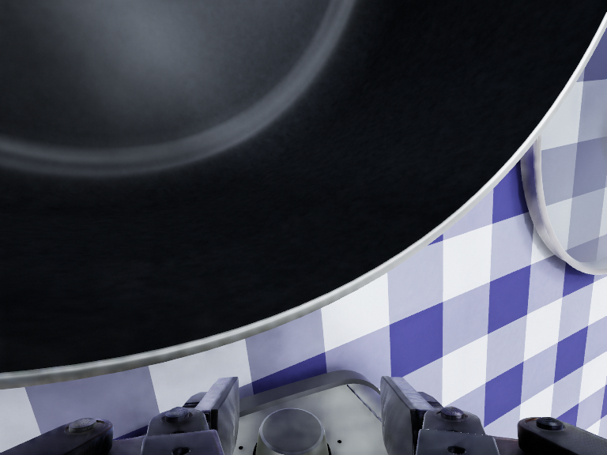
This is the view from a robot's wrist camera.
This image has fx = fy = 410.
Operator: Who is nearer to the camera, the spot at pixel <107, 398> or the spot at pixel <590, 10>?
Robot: The spot at pixel <590, 10>, I think.
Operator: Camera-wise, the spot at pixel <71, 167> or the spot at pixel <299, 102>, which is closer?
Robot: the spot at pixel <71, 167>
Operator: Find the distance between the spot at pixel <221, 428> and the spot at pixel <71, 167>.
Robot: They're about 4 inches apart.
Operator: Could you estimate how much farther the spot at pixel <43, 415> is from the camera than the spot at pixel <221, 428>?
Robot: It's 2 inches deeper.
